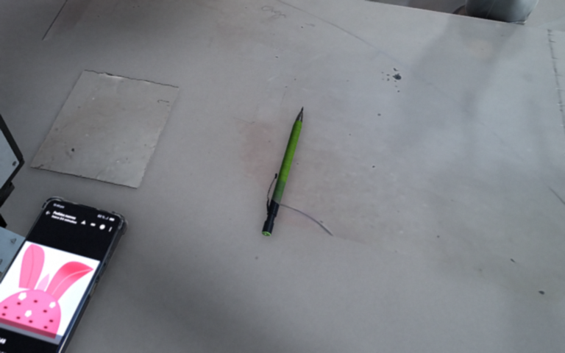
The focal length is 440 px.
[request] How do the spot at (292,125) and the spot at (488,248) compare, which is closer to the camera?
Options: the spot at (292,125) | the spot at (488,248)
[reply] the spot at (488,248)
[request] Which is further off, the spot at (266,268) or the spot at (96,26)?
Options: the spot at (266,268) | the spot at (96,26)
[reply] the spot at (96,26)
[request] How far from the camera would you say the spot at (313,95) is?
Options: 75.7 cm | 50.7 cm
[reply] 50.7 cm
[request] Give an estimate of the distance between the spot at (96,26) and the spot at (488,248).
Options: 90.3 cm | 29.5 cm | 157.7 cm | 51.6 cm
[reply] 51.6 cm
